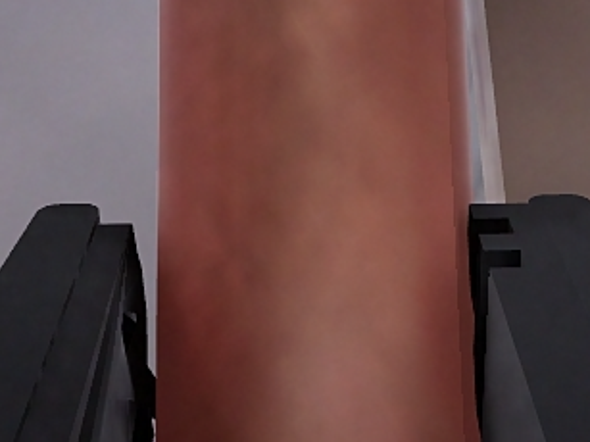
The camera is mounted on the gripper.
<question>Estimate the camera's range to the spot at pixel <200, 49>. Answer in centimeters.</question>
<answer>About 6.6 cm.</answer>
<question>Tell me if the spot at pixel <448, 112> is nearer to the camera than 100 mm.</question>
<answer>Yep</answer>
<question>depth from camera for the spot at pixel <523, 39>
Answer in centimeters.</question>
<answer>Depth: 8.4 cm.</answer>
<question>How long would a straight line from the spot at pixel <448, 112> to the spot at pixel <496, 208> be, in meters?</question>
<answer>About 0.006 m apart.</answer>
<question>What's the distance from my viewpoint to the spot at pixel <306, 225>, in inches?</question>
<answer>About 2.4 in.</answer>
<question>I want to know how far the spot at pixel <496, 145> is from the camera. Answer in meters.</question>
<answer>Depth: 0.085 m.</answer>
